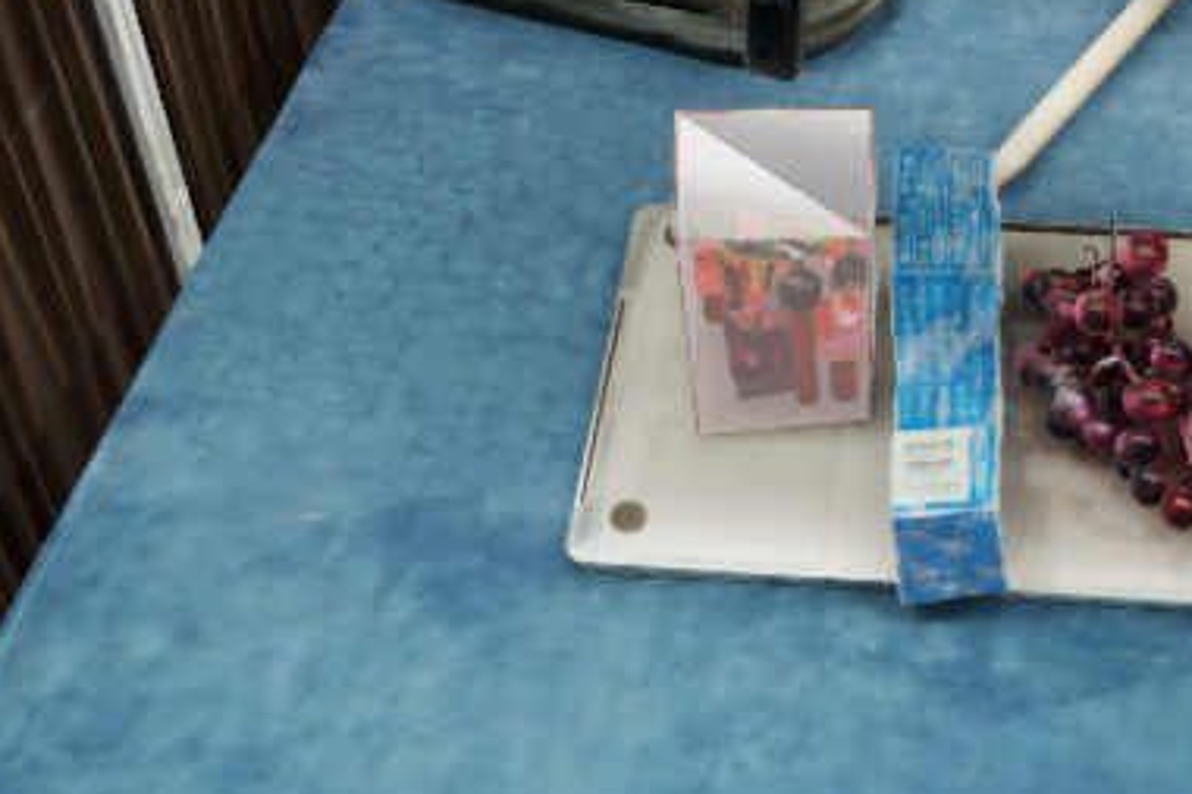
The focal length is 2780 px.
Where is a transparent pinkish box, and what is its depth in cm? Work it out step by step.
Pixel: (773, 277)
Opposite edges: (774, 109), (774, 429)
Size in the image = 429 − 109 = 320 px
Real size ≈ 13.7 cm
Distance from the camera = focal length × real size / size in the image = 2780 × 13.7 / 320 = 119.0 cm
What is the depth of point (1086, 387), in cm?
115.3
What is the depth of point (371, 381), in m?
1.249
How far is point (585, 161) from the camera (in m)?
1.333
